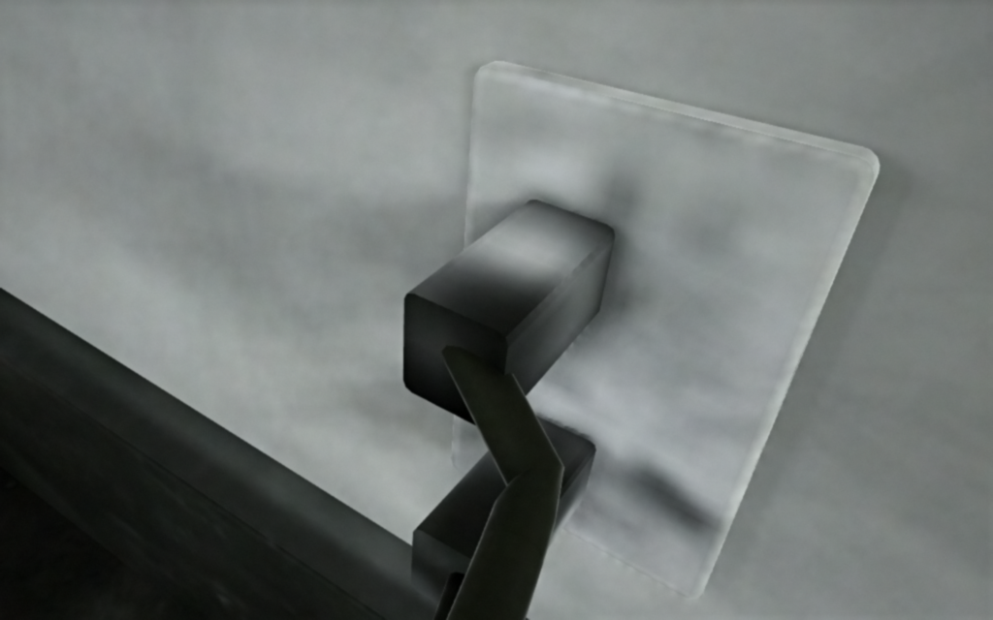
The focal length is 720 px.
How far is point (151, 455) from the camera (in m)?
0.237
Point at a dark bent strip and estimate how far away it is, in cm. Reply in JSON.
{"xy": [513, 545], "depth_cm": 8.1}
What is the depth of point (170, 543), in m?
0.266
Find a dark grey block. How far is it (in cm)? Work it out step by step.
Pixel: (535, 254)
Endpoints: (408, 389), (613, 232)
Size in pixels = √((613 − 408)² + (389 − 232)²) = 258 px
Actual size ≈ 4.2 cm
Distance = focal length × actual size / size in pixels = 720 × 4.2 / 258 = 11.7 cm
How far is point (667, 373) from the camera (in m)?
0.128
